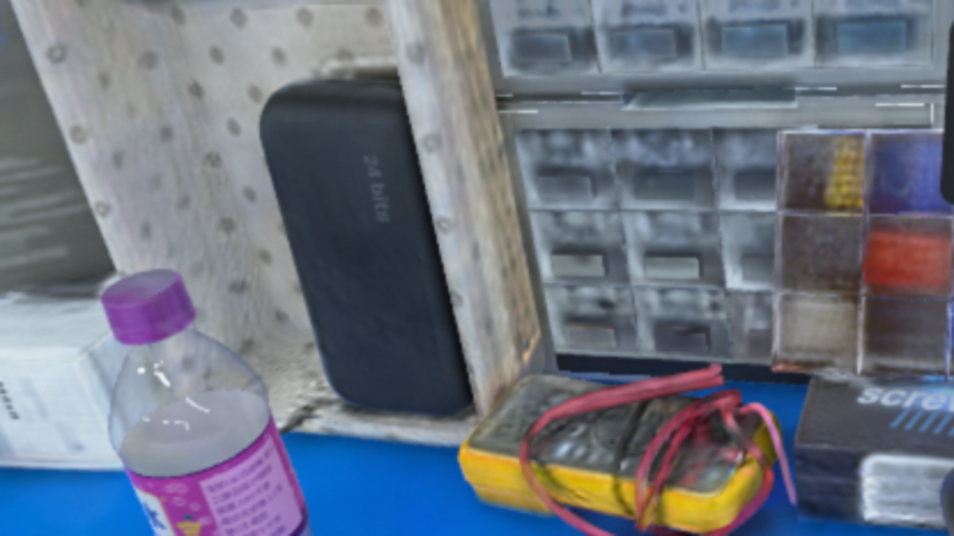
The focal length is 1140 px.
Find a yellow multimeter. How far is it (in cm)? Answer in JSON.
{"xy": [541, 442], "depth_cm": 64.0}
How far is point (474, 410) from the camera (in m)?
0.729
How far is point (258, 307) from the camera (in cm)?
81.5
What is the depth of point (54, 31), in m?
0.647
